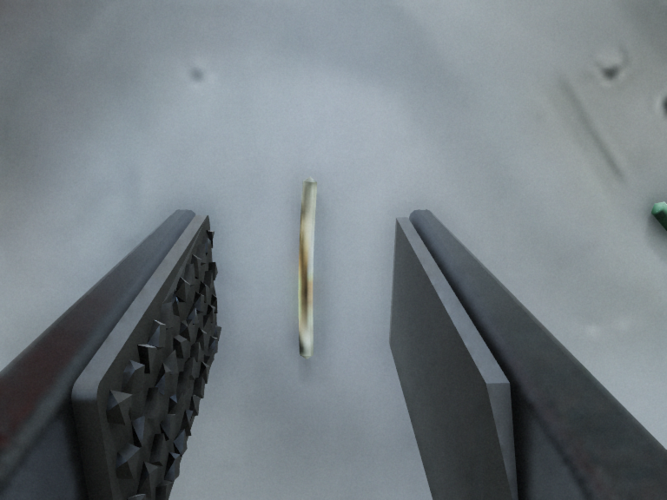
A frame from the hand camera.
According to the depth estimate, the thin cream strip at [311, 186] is 11.7 centimeters from the camera.
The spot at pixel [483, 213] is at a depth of 12.5 centimeters.
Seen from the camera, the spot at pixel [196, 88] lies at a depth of 11.5 centimeters.
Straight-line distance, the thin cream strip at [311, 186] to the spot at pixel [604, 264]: 7.5 centimeters.
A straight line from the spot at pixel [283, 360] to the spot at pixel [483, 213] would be 5.9 centimeters long.
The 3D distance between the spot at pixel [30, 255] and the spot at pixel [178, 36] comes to 5.8 centimeters.
